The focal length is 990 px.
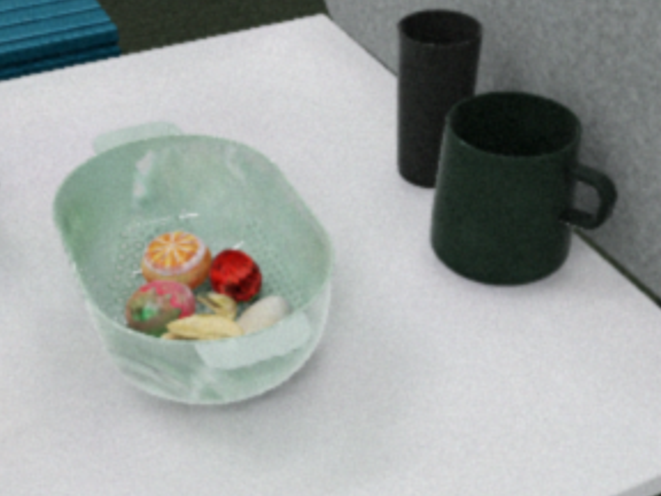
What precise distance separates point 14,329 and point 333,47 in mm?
554

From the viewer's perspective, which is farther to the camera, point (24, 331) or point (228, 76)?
point (228, 76)

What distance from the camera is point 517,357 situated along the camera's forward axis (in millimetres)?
755

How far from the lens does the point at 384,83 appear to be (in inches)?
43.43

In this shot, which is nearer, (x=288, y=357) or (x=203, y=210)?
(x=288, y=357)

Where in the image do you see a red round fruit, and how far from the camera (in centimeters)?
(242, 281), 77.2 centimeters

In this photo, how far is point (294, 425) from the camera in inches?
27.61

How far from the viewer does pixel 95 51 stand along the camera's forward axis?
1230 millimetres

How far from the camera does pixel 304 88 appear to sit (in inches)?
43.15

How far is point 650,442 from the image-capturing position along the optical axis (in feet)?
2.250

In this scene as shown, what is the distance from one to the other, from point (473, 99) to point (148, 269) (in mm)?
301

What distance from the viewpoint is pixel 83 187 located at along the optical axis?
802 mm

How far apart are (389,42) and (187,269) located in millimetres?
443

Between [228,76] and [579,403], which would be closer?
[579,403]

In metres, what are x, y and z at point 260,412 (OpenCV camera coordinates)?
(-0.050, 0.118, 0.712)

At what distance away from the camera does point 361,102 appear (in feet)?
3.512

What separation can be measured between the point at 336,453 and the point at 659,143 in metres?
0.339

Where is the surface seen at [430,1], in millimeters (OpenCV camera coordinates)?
(101, -248, 1004)
